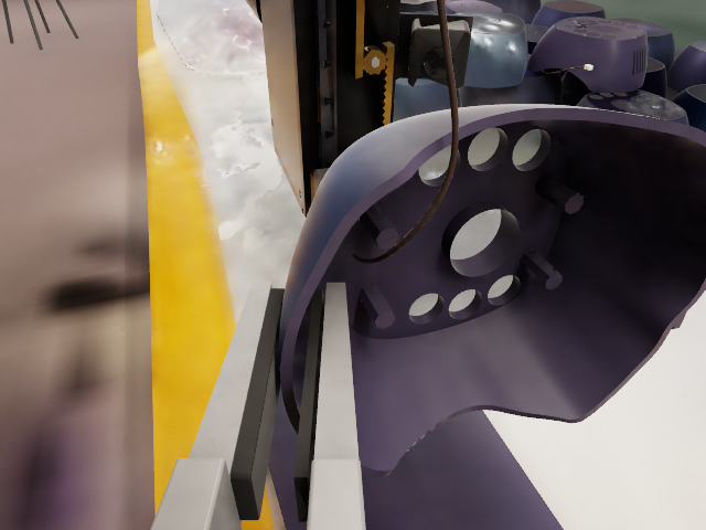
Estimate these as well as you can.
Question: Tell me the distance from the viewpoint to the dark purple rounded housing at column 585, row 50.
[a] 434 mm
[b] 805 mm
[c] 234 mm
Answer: [a]

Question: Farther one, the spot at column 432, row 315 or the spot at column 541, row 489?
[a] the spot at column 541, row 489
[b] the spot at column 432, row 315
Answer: [a]

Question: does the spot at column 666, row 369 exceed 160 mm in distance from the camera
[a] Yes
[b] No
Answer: [a]

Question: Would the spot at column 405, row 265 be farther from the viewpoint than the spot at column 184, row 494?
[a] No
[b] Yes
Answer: [b]

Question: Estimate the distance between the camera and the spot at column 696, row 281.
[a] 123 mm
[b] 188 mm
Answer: [a]

